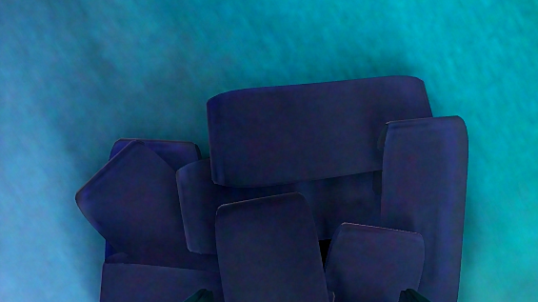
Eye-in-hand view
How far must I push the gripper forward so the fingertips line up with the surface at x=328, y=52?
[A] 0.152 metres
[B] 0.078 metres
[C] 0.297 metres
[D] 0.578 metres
B
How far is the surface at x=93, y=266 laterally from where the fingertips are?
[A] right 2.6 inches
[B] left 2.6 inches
B
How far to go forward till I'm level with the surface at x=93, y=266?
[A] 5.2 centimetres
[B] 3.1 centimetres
B
